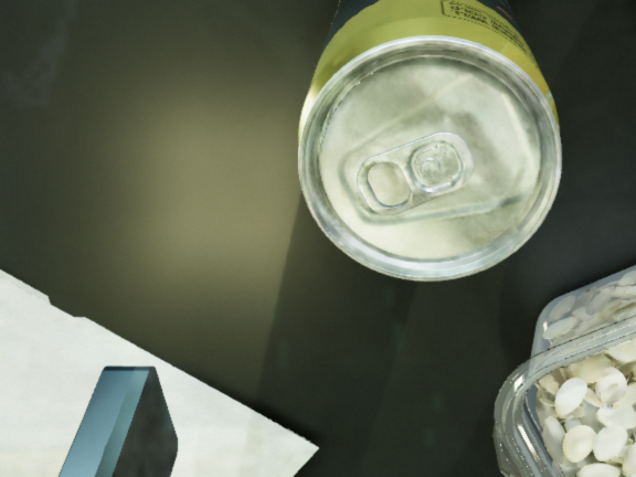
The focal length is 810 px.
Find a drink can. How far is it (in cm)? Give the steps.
Pixel: (440, 124)
Edge pixels: (298, 140), (560, 140)
Span in the image = 560 − 298 = 262 px
Physical span ≈ 5.3 cm
Distance = focal length × physical span / span in the image = 810 × 5.3 / 262 = 16.4 cm
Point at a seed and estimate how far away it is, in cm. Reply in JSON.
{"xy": [582, 446], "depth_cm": 32.4}
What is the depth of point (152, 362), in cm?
36.5
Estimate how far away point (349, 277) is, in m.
0.348
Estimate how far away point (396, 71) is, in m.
0.159
